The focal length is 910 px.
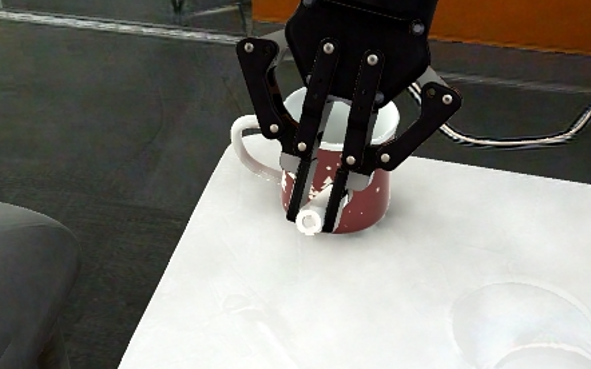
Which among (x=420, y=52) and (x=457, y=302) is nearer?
(x=420, y=52)

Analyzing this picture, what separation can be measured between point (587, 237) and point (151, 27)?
1773 millimetres

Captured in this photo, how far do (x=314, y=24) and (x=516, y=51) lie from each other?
171.9cm

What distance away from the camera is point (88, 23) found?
2.366m

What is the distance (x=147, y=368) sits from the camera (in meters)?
0.615

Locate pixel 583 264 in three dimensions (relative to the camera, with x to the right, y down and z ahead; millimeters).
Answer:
(226, 62, 708)

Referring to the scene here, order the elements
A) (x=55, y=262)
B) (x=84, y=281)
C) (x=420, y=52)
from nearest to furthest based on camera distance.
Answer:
(x=420, y=52) < (x=55, y=262) < (x=84, y=281)

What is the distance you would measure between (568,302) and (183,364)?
11.27 inches

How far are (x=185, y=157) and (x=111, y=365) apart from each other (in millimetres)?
578

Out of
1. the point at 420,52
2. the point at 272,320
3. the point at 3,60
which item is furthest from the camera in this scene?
the point at 3,60

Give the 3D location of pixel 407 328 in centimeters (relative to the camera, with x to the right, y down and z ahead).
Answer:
(8.0, 10.3, 64.9)

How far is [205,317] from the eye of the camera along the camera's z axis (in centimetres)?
65.4

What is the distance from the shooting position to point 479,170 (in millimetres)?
806

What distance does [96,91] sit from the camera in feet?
6.935

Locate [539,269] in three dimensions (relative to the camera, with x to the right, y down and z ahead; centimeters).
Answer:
(18.9, 6.6, 70.2)

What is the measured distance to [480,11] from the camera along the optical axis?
209.6 cm

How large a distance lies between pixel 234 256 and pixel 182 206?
1.088 m

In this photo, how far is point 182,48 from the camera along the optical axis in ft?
7.499

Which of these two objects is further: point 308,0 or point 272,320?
point 272,320

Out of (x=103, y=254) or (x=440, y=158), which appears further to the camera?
(x=440, y=158)

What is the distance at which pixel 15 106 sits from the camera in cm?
205.5

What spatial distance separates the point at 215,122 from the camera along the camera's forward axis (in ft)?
6.637

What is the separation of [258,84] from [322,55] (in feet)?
0.135
